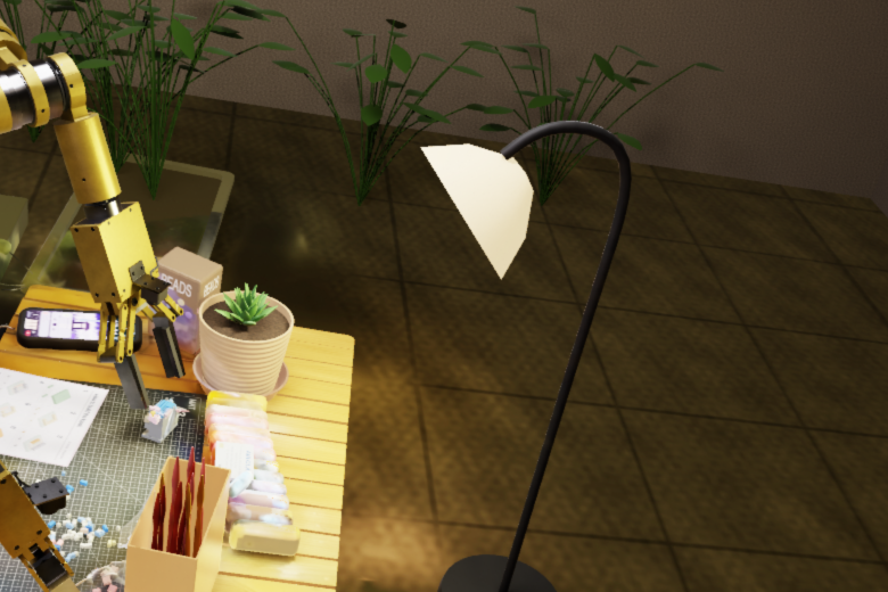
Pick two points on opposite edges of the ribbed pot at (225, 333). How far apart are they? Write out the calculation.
Real size: about 11.5 cm
Edges: (200, 338), (289, 338)
Size in the image = 289 - 200 = 89 px
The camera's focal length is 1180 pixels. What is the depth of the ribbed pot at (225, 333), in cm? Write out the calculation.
Depth = focal length * real size / size in the image = 1180 * 11.5 / 89 = 152.5 cm
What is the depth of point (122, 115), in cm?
251.0
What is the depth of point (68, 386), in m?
1.534
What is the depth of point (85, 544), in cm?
130.0
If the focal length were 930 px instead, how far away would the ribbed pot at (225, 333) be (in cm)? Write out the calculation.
Depth = focal length * real size / size in the image = 930 * 11.5 / 89 = 120.2 cm
